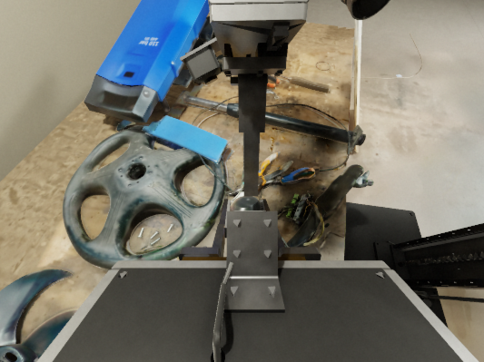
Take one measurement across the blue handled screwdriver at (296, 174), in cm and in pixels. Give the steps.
Physical size ≈ 12.2 cm
Edge pixels: (269, 180), (315, 171)
Size in the image = √((315 - 269)² + (180 - 171)²) = 47 px
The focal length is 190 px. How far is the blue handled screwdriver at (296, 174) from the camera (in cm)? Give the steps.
Depth = focal length × physical size / size in the image = 190 × 12.2 / 47 = 49.3 cm
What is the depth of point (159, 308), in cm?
8.6
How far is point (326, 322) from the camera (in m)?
0.08
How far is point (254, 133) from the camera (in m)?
0.14
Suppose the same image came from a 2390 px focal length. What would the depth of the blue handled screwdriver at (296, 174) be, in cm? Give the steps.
Depth = focal length × physical size / size in the image = 2390 × 12.2 / 47 = 620.4 cm
